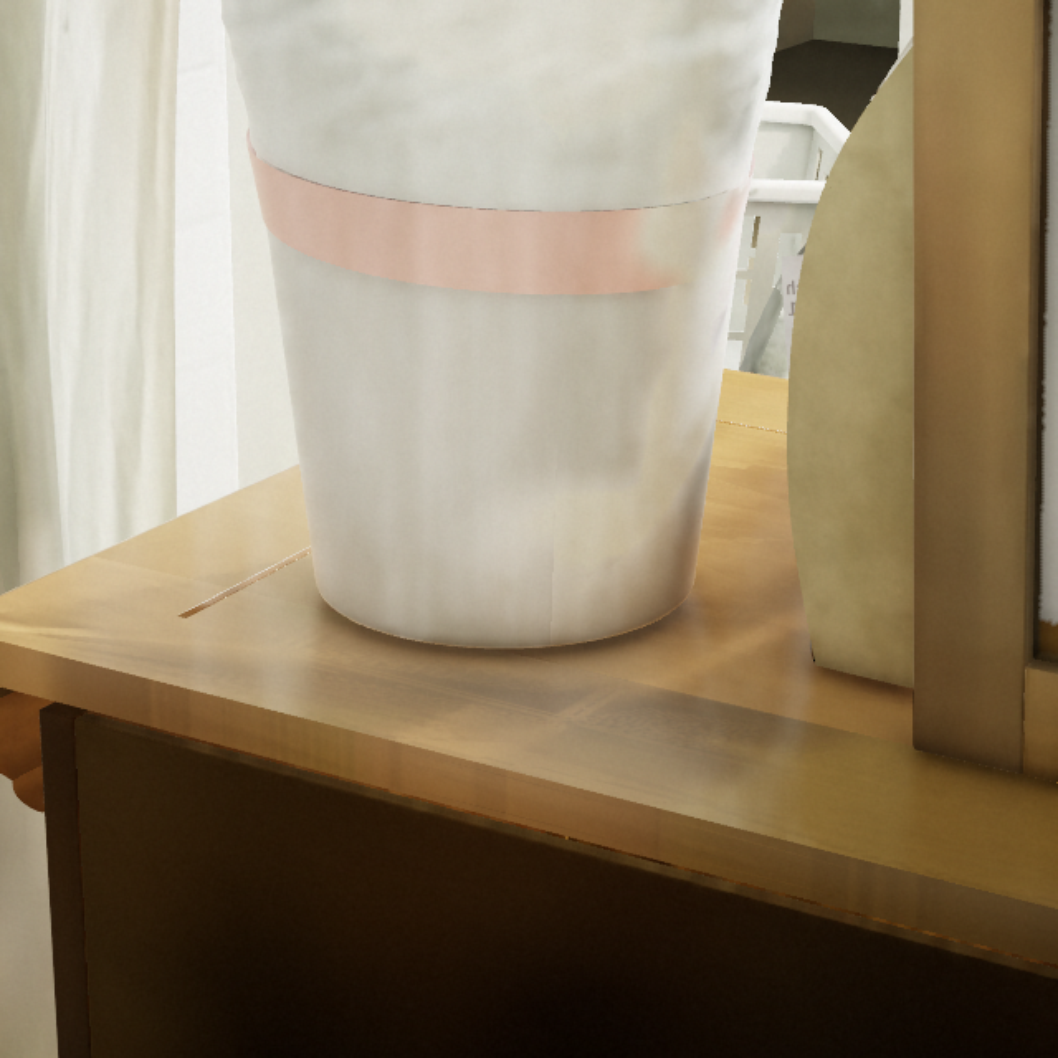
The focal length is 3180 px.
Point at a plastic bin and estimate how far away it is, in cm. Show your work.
Position in the image: (528, 500)
Edge pixels: (296, 439), (713, 434)
Apparent size = √((713 - 296)² + (439 - 434)²) = 417 px
Actual size ≈ 16.6 cm
Depth = focal length × actual size / apparent size = 3180 × 16.6 / 417 = 126.6 cm
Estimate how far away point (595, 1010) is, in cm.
117.0
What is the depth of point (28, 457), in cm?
203.6
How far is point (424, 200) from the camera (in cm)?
117.6
